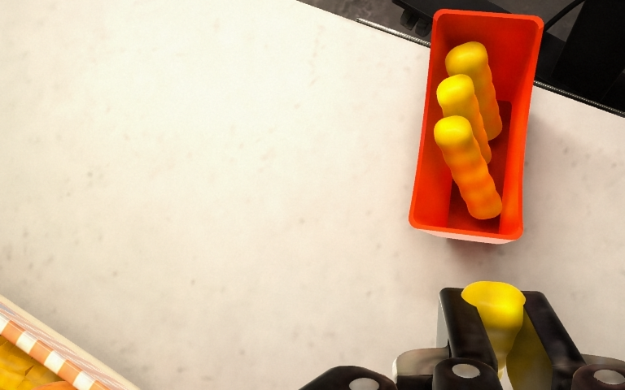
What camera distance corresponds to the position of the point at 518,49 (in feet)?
0.825

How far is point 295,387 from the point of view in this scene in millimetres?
286

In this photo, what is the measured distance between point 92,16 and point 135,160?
7.6cm

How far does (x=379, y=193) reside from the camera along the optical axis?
0.972ft

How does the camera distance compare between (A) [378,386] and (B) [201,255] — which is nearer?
(A) [378,386]

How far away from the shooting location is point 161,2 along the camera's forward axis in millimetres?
331

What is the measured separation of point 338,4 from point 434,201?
1.062 meters

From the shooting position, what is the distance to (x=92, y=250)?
31.2 centimetres

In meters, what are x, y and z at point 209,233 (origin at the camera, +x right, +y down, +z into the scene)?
(-0.045, 0.017, 0.305)

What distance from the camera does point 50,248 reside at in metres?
0.315

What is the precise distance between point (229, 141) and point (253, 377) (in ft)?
0.335

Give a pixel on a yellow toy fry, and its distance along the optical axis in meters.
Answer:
[449, 135], 0.243 meters

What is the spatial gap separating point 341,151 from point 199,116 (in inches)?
2.63

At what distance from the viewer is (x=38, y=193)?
322 mm

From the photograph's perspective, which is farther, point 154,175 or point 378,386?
point 154,175

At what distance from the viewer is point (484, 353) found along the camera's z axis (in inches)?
5.28

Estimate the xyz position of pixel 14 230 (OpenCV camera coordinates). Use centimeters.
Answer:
(-13.6, 1.6, 32.0)

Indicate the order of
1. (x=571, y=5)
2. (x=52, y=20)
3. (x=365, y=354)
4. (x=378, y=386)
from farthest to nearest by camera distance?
(x=571, y=5) > (x=52, y=20) > (x=365, y=354) > (x=378, y=386)
